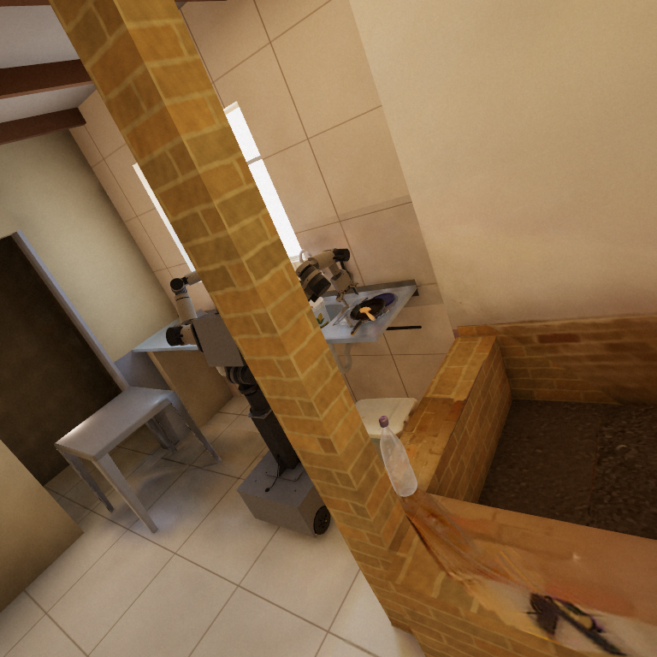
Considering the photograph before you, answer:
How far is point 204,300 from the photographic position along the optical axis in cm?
358.4

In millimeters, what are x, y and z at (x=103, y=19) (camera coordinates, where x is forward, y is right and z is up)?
(852, -449, 618)

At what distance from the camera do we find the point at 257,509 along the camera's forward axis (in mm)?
2468

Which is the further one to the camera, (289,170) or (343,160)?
(289,170)

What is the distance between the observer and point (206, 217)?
1011mm

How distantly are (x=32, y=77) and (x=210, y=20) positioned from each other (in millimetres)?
934

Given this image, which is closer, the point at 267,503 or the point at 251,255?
the point at 251,255

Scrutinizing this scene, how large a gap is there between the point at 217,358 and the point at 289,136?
124.7cm

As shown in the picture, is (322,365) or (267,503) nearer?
(322,365)

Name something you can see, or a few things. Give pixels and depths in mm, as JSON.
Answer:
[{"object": "black frying pan", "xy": [375, 303], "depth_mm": 2351}, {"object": "empty clear plastic bottle", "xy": [397, 452], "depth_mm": 1519}, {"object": "grey table", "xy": [140, 405], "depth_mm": 3047}]

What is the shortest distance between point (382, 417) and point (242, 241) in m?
0.82

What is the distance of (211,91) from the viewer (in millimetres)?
983

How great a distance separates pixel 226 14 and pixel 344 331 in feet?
5.53

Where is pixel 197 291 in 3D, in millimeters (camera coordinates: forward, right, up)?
(3561, -1097, 311)

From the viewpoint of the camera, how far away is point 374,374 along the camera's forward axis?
297.7 cm

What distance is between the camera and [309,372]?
3.916ft

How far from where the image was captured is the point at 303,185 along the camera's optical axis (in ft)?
7.97

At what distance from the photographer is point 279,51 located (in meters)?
2.08
